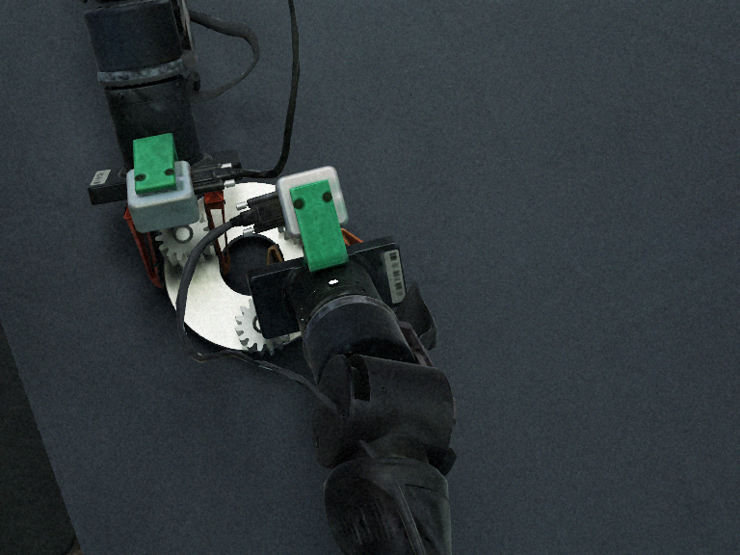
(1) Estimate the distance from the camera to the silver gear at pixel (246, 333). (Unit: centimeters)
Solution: ~60.7 cm
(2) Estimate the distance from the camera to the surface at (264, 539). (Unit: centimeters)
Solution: ~61.7 cm
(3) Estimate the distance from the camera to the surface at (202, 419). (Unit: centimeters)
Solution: ~63.5 cm
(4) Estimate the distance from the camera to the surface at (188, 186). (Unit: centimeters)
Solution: ~53.3 cm
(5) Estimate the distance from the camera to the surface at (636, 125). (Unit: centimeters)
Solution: ~72.2 cm
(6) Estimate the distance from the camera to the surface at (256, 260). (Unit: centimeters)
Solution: ~66.9 cm
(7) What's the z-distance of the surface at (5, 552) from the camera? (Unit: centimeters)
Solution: ~113.8 cm
